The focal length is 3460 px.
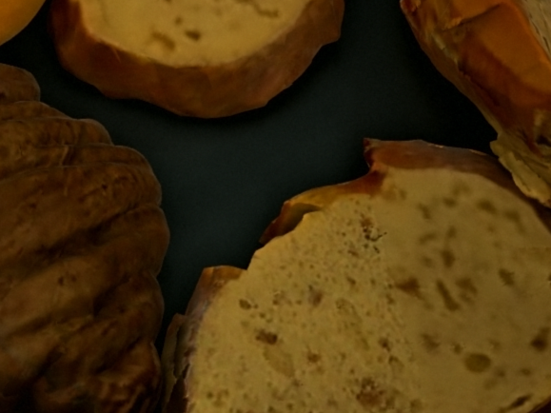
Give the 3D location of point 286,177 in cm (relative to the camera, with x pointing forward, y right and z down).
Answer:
(91.0, 0.3, -0.8)

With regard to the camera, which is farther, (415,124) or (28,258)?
(415,124)

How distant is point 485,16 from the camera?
0.884 meters

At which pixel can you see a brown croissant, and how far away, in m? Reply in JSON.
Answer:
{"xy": [15, 202], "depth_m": 0.854}

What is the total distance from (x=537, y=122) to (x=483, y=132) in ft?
0.160

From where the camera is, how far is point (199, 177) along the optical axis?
2.972 feet

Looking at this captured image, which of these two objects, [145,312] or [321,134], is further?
[321,134]

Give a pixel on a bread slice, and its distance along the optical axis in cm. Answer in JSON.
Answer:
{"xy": [409, 339], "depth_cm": 87.1}

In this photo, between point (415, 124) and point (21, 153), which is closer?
point (21, 153)

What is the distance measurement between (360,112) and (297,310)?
0.245ft

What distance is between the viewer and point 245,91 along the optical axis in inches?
35.56

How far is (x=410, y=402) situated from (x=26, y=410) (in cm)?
9.6

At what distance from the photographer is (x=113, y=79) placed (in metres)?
0.903

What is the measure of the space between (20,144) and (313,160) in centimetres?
8.8

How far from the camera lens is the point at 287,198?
2.977ft

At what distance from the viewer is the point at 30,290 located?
848mm

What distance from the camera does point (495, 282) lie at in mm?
882

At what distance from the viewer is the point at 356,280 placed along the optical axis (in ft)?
2.870

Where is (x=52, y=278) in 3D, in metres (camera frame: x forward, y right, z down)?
(0.849, -0.055, 0.018)
